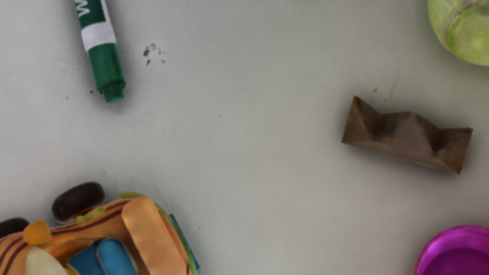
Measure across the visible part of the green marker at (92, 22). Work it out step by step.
True size ≈ 1.6 cm
Edges: (79, 26), (109, 18)
Size in the image = √((109 − 79)² + (26 − 18)²) = 31 px
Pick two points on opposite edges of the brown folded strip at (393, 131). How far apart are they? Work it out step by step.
True size ≈ 6.3 cm
Edges: (347, 119), (466, 152)
Size in the image = √((466 − 347)² + (152 − 119)²) = 123 px
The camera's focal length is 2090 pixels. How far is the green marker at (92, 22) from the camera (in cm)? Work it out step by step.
Distance from the camera = focal length × true size ÷ size in the image = 2090 × 1.6 ÷ 31 = 107.9 cm
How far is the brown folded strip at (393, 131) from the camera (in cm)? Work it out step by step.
Distance from the camera = focal length × true size ÷ size in the image = 2090 × 6.3 ÷ 123 = 107.0 cm
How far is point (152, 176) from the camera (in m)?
1.095
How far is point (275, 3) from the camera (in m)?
1.110
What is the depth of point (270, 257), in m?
1.086
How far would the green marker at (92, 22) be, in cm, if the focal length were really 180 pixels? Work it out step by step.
Distance from the camera = focal length × true size ÷ size in the image = 180 × 1.6 ÷ 31 = 9.3 cm
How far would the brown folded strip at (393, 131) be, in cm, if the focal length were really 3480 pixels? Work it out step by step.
Distance from the camera = focal length × true size ÷ size in the image = 3480 × 6.3 ÷ 123 = 178.2 cm
